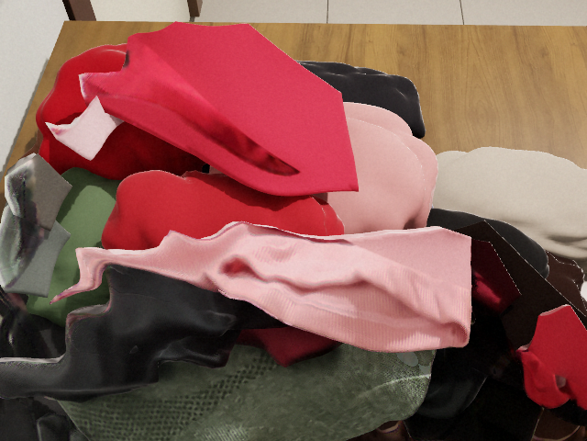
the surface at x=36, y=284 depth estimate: 541 millimeters
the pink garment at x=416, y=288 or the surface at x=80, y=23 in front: The pink garment at x=416, y=288
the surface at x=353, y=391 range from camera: 464 millimeters
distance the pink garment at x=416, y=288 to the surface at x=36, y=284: 302 millimeters
